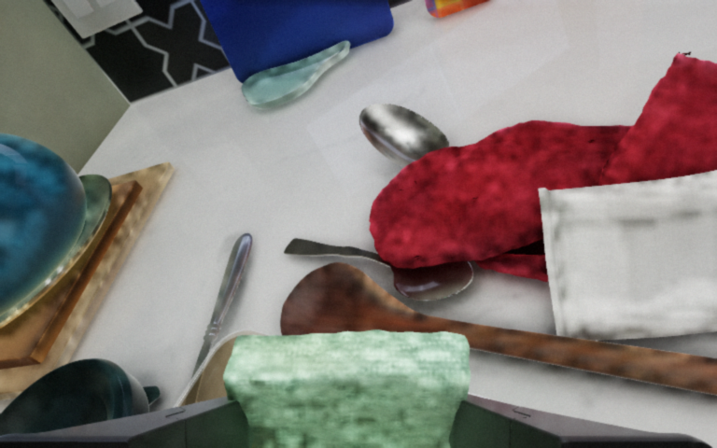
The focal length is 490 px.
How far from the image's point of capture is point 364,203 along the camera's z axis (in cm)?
39.2

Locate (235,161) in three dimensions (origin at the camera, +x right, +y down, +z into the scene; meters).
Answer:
(-0.133, -0.067, 0.527)

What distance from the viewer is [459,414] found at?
0.443 ft

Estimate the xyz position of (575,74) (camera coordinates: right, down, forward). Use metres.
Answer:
(0.178, -0.123, 0.399)

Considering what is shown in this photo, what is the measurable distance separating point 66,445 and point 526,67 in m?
0.439

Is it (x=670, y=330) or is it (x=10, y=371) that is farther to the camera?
(x=10, y=371)

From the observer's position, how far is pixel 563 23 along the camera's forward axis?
1.501ft

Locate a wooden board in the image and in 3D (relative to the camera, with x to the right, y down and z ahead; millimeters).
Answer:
(103,278), at (-236, 50, 450)

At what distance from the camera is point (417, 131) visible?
40.4cm

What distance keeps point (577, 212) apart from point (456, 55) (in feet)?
1.013

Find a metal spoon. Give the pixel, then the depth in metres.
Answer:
(388,131), 0.408 metres

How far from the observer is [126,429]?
3.59 inches

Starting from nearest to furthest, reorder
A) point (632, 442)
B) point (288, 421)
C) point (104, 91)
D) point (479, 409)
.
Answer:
point (632, 442), point (479, 409), point (288, 421), point (104, 91)

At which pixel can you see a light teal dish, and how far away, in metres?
(281, 81), 0.612 metres

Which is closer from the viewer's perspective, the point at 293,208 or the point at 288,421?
the point at 288,421

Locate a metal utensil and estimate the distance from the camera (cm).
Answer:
(231, 270), 38.4 cm

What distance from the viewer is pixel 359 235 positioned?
36.9 cm

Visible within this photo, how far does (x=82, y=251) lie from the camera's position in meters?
0.440

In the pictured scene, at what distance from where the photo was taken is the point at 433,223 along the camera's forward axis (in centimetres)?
31.1

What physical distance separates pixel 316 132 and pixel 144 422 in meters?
0.426

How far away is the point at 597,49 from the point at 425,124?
0.161 meters
